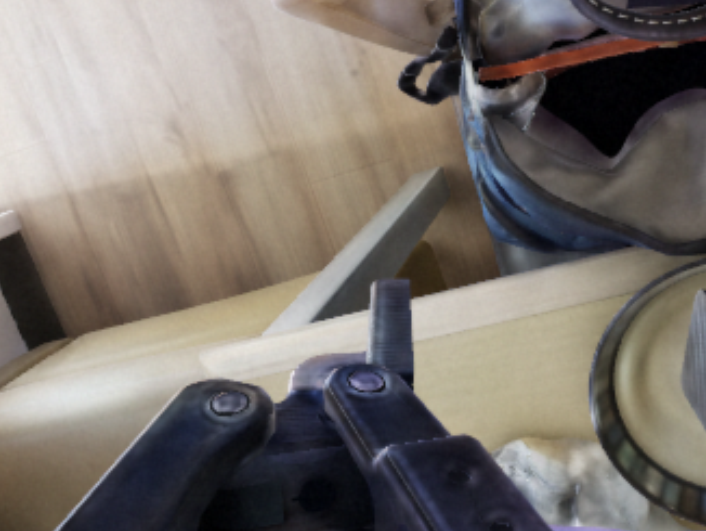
What depth does the camera see the backpack located at (607,68) at?
A) 0.76 m
B) 1.52 m
A) 0.76 m
What depth does the camera see the surface at (172,378) at?
A) 1.17 m
B) 2.32 m
C) 3.28 m
D) 1.65 m
A) 1.17 m
What depth does the camera see the surface at (185,263) at?
A) 7.07 m
B) 0.77 m
C) 3.37 m
D) 1.61 m
D) 1.61 m
What depth does the camera see the surface at (317,76) at?
A) 0.82 m
B) 2.48 m
C) 1.43 m
D) 4.31 m
C) 1.43 m
What depth does the camera see the surface at (334,454) at?
A) 0.12 m
B) 0.07 m
C) 0.21 m
A) 0.12 m
What depth does the camera see the surface at (154,57) at?
A) 1.06 m
B) 0.75 m
C) 1.50 m
C) 1.50 m
